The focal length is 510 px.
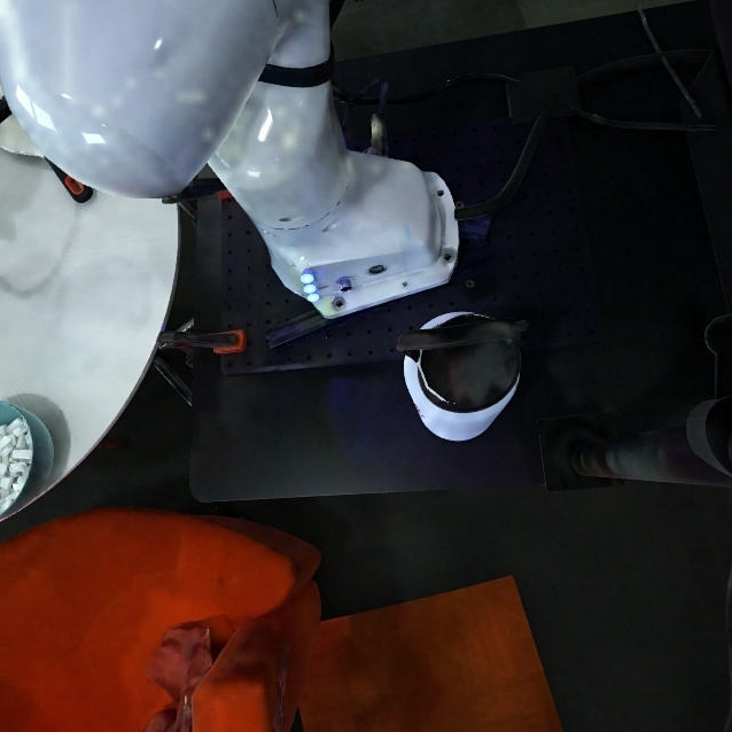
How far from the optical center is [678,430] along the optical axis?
29.5 centimetres

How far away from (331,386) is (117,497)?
119.4cm

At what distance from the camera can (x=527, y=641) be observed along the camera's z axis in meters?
1.272

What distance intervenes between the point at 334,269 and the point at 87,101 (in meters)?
0.309

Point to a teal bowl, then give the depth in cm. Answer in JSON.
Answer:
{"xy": [31, 490], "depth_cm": 69.7}

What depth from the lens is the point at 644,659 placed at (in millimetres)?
1226

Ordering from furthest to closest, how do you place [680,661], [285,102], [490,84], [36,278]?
1. [680,661]
2. [36,278]
3. [490,84]
4. [285,102]

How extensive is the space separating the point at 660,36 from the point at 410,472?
0.641 meters

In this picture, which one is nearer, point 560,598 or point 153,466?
point 560,598

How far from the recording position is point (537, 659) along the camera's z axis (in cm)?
126.1

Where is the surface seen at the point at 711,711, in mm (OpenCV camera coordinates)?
(803, 803, 1184)

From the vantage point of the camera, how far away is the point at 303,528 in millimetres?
1416

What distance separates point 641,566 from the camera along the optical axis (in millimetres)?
1265

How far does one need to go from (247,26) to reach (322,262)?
255 mm

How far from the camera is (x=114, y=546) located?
1045 millimetres

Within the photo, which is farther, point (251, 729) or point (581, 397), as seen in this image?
point (251, 729)

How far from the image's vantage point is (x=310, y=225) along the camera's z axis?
18.02 inches

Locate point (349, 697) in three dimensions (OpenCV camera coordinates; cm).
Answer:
(-4.3, 85.2, 131.2)
